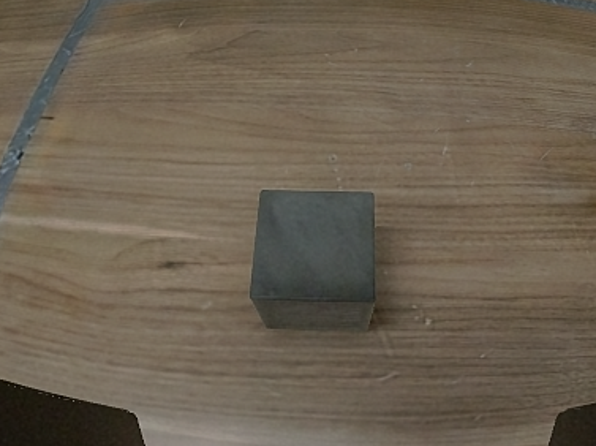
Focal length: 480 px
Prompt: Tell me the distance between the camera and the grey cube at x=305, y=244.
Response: 202 mm

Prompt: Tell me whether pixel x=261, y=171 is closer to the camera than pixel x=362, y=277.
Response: No

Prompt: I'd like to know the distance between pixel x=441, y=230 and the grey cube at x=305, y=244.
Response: 94 mm

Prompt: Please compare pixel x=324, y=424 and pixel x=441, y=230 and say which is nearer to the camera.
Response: Pixel x=324, y=424

